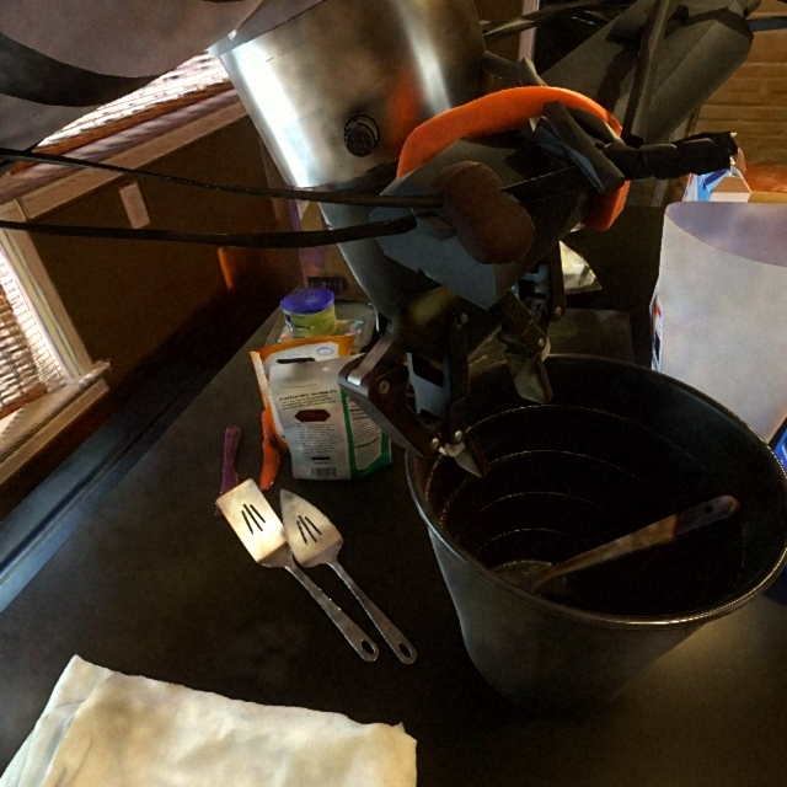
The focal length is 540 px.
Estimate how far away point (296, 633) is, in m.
0.597
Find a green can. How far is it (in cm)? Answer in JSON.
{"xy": [299, 298], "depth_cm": 93.1}
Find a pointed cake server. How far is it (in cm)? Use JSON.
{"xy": [294, 504], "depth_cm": 69.8}
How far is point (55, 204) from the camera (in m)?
1.216
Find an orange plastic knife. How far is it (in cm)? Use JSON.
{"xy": [267, 444], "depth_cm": 82.3}
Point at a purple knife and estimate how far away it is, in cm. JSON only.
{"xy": [233, 439], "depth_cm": 83.2}
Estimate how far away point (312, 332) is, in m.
0.923
